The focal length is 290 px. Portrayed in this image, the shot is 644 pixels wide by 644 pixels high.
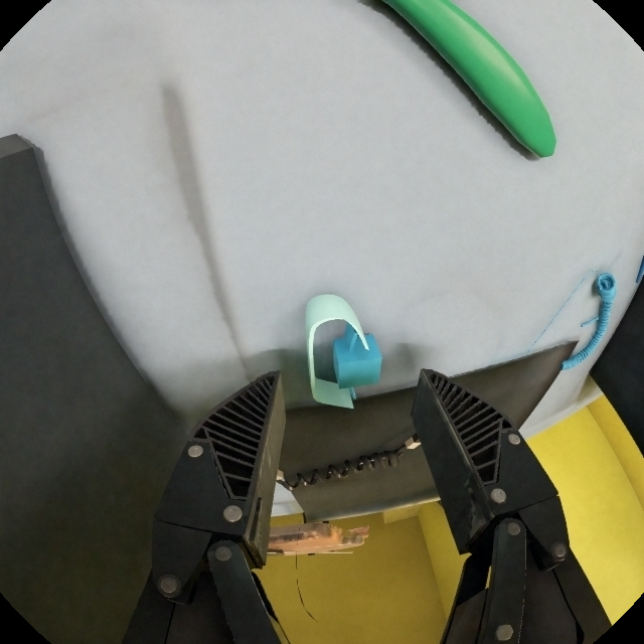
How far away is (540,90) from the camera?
70 mm

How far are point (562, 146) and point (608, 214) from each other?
7.4cm

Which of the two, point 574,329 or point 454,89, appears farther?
point 574,329

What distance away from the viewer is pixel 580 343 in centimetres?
19.3

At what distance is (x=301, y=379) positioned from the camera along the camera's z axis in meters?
0.160

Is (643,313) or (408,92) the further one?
(643,313)

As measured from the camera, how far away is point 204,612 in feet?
0.113

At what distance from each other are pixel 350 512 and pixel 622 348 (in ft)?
1.316

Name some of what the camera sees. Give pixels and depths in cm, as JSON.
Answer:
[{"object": "paint brush", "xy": [525, 117], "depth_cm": 7.0}, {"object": "dark coiled cable", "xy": [369, 465], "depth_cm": 22.1}]

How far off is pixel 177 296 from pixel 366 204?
0.087m

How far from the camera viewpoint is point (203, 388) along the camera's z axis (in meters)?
0.155

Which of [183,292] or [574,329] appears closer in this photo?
[183,292]

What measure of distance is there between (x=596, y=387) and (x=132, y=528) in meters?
0.533

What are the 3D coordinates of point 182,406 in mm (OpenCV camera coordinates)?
(-88, 53, 163)

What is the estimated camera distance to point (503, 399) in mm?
216

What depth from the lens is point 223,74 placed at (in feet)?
0.214

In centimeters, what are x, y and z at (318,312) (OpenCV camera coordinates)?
(-0.1, -0.4, 11.6)

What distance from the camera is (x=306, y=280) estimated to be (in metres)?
0.120
